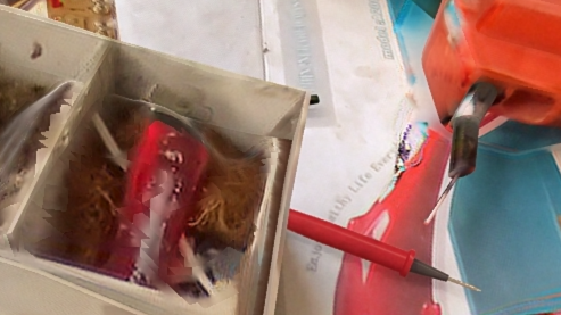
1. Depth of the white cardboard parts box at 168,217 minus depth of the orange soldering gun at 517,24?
-11.3 cm.
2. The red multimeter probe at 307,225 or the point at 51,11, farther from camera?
The point at 51,11.
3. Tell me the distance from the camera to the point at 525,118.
28.6 cm.
